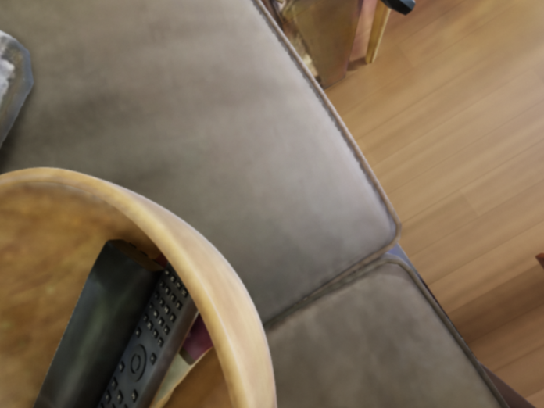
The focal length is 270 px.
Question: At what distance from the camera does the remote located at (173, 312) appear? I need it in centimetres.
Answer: I'd estimate 18.6 centimetres.

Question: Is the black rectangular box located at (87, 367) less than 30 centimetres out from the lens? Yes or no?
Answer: yes

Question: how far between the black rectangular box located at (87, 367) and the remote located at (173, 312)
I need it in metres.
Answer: 0.084 metres

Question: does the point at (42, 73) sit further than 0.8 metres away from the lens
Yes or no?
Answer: no

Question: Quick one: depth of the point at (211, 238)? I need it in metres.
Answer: Maybe 0.284 metres.

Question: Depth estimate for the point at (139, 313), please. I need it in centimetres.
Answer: I'd say 20.4 centimetres.

